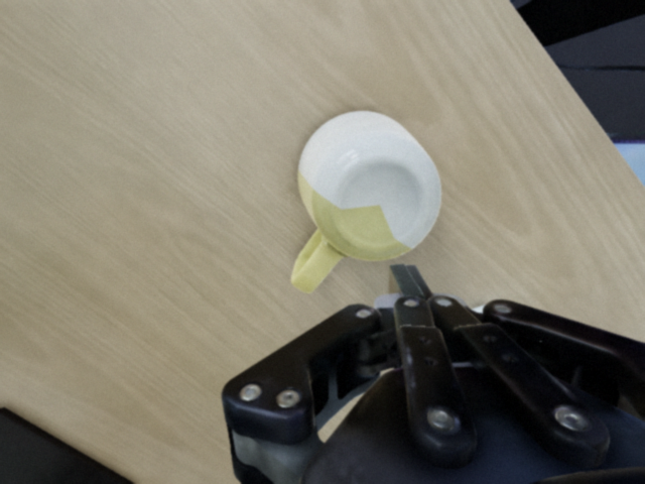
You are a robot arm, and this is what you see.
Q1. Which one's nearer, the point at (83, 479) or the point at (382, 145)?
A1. That's the point at (382, 145).

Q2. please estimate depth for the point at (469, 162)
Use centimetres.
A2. That's 28.7 centimeters.

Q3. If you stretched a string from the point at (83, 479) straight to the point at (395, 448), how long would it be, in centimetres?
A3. Somewhere around 46.9 centimeters.

